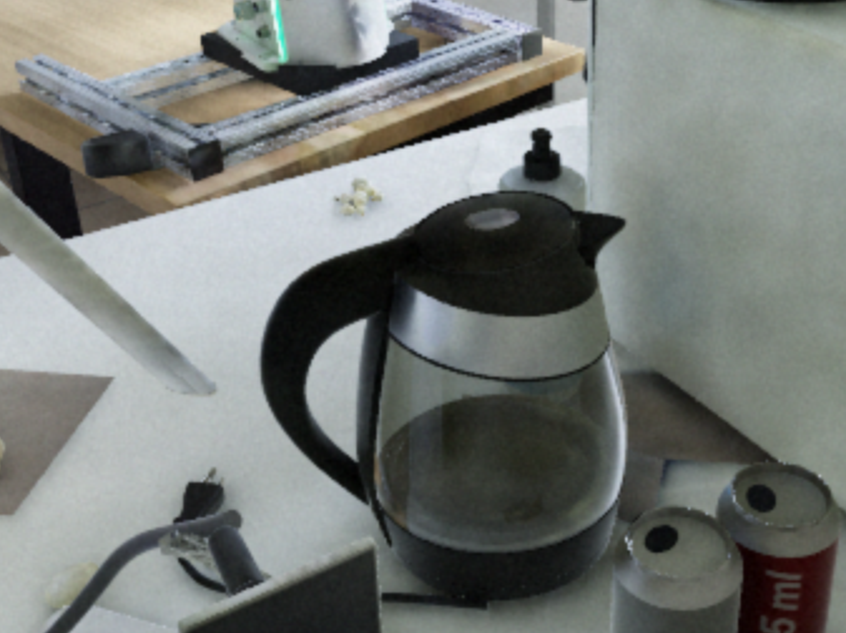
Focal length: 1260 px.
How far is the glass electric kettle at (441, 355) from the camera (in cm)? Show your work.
Actual span ≈ 22.7 cm
Edges: (440, 206), (445, 582)
Span in the image = √((445 − 440)² + (582 − 206)²) = 376 px
Distance = focal length × actual span ÷ span in the image = 1260 × 22.7 ÷ 376 = 76.1 cm
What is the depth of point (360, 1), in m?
1.41
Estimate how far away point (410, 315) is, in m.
0.70
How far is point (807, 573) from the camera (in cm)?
65.2
